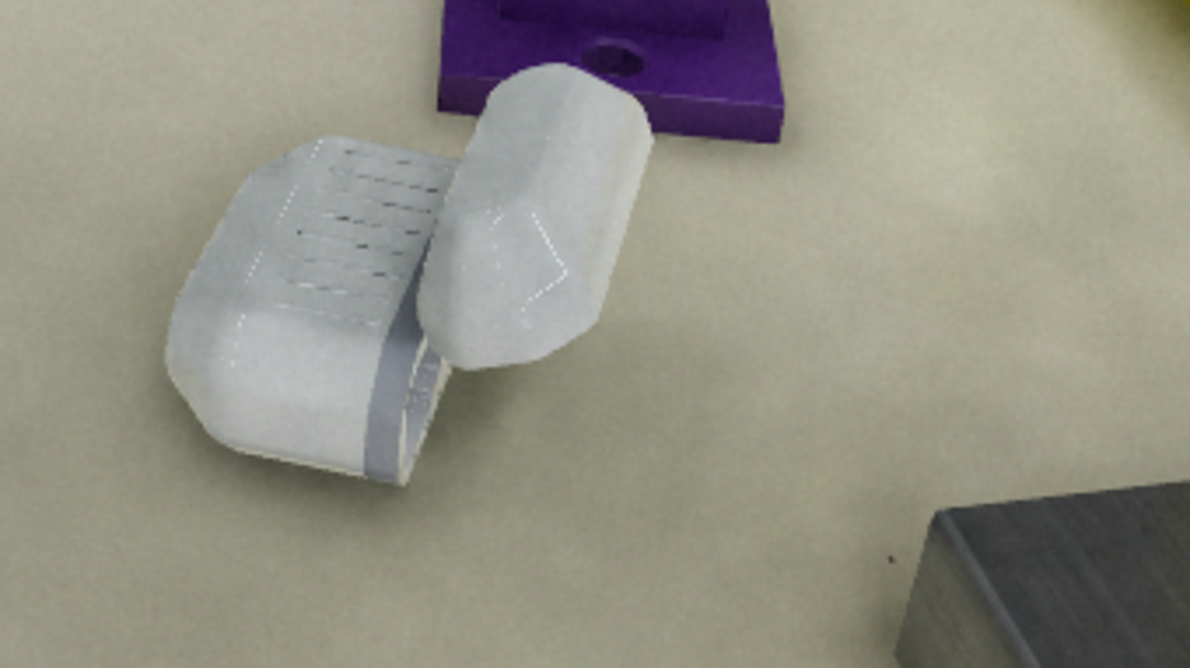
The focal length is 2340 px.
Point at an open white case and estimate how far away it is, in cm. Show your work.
Location: (397, 246)
Opposite edges: (206, 431), (613, 87)
Span in pixels = √((613 − 206)² + (431 − 87)²) = 533 px
Physical span ≈ 6.4 cm
Distance = focal length × physical span ÷ span in pixels = 2340 × 6.4 ÷ 533 = 28.1 cm
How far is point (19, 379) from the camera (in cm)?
28.9
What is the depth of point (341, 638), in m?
0.261
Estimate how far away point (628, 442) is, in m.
0.296
